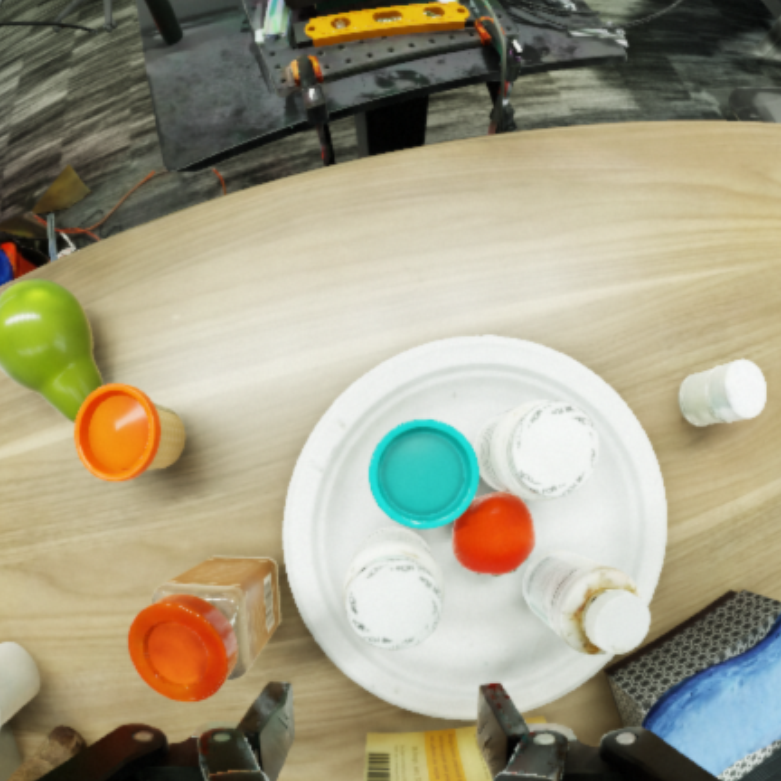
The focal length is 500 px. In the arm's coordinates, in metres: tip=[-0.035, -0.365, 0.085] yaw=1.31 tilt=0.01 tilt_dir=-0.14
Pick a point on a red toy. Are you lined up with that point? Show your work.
Red toy: at (507, 541)
Where the gripper would land: (385, 637)
Offset right in the picture ≈ 0.058 m
Offset up in the picture ≈ 0.040 m
Picture right, in the arm's axes = (cos(yaw), sin(yaw)) = (cos(1.31), sin(1.31)) = (0.258, 0.966)
Picture up, in the arm's axes = (-sin(yaw), cos(yaw)) = (-0.966, 0.258)
Move = offset right × picture right + offset up × picture up = 0.058 × (0.258, 0.966) + 0.040 × (-0.966, 0.258) = (-0.024, 0.066) m
New position = tip + move = (-0.035, -0.365) + (-0.024, 0.066) = (-0.059, -0.299) m
Distance to move = √((-0.024)² + 0.066²) = 0.070 m
Lined up (within 0.02 m)? 0.070 ≥ 0.02, so no
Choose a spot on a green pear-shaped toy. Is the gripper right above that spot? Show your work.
Green pear-shaped toy: at (28, 348)
Where the gripper would land: (385, 637)
Offset right in the picture ≈ -0.201 m
Offset up in the picture ≈ 0.136 m
Picture right, in the arm's axes = (cos(yaw), sin(yaw)) = (cos(1.31), sin(1.31)) = (0.258, 0.966)
Picture up, in the arm's axes = (-sin(yaw), cos(yaw)) = (-0.966, 0.258)
Move = offset right × picture right + offset up × picture up = -0.201 × (0.258, 0.966) + 0.136 × (-0.966, 0.258) = (-0.183, -0.159) m
New position = tip + move = (-0.035, -0.365) + (-0.183, -0.159) = (-0.218, -0.524) m
Distance to move = √((-0.183)² + (-0.159)²) = 0.242 m
Lined up (within 0.02 m)? 0.242 ≥ 0.02, so no
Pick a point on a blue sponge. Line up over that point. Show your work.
Blue sponge: at (765, 711)
Where the gripper would land: (385, 637)
Offset right in the picture ≈ 0.207 m
Offset up in the picture ≈ -0.065 m
Picture right, in the arm's axes = (cos(yaw), sin(yaw)) = (cos(1.31), sin(1.31)) = (0.258, 0.966)
Picture up, in the arm's axes = (-sin(yaw), cos(yaw)) = (-0.966, 0.258)
Move = offset right × picture right + offset up × picture up = 0.207 × (0.258, 0.966) + (-0.065) × (-0.966, 0.258) = (0.116, 0.183) m
New position = tip + move = (-0.035, -0.365) + (0.116, 0.183) = (0.081, -0.182) m
Distance to move = √(0.116² + 0.183²) = 0.217 m
Lined up already (within 0.02 m)? 0.217 ≥ 0.02, so no
